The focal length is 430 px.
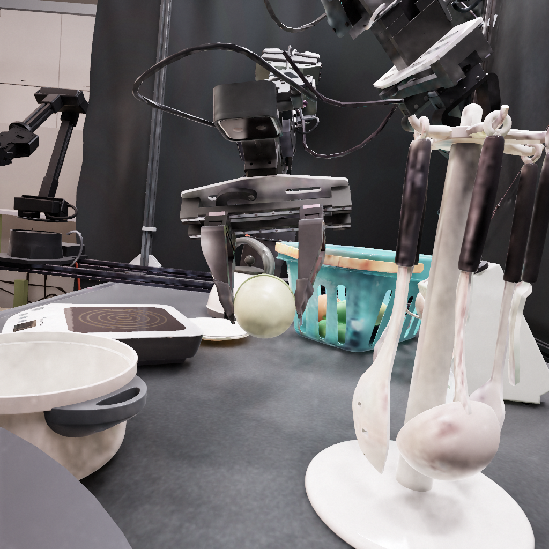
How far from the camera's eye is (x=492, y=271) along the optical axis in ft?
1.35

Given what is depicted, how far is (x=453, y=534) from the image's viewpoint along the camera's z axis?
211 mm

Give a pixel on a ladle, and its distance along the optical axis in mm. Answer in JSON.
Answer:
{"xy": [440, 445], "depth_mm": 192}

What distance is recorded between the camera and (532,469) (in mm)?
300

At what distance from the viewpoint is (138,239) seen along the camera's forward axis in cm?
109.5

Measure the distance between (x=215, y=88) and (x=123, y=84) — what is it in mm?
918

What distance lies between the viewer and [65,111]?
102.1cm

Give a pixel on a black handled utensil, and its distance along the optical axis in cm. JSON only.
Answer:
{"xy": [540, 216], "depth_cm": 20.3}

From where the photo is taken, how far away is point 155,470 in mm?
253

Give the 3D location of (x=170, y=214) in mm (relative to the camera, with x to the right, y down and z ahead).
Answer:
(-259, -151, 1083)

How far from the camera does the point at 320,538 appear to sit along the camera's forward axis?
0.21 metres

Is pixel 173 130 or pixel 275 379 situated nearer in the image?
pixel 275 379

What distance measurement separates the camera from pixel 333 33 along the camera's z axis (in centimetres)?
101.8

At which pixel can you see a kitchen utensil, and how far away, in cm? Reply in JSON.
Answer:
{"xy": [370, 407], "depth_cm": 22.4}

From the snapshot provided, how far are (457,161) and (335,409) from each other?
0.750 ft

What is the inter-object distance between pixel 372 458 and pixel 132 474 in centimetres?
13.5

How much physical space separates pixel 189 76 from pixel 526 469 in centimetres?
103.3

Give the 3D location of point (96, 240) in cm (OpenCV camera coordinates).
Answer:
(-46.8, -8.9, 113.8)

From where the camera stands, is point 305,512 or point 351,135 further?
point 351,135

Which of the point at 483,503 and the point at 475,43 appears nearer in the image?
the point at 483,503
